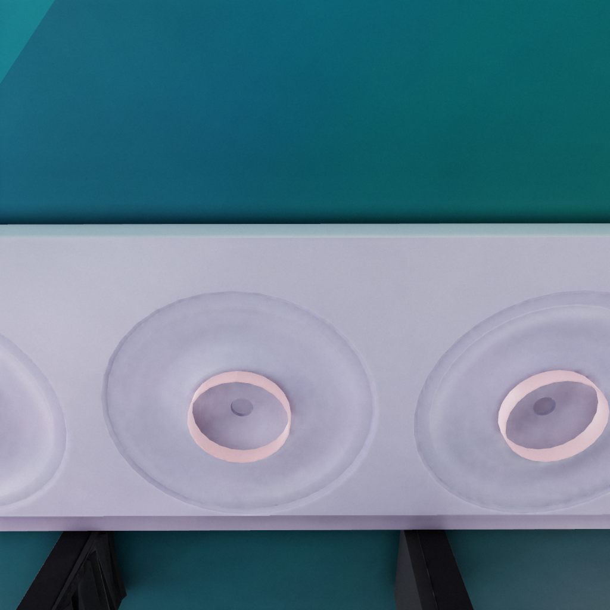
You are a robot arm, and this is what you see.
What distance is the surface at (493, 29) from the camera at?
Around 7.5 centimeters.
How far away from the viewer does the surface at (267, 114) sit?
Around 8.0 centimeters.
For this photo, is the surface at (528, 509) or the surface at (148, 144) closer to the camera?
The surface at (148, 144).
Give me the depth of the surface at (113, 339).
Around 8.9 centimeters.
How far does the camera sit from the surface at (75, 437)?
Around 9.9 centimeters.
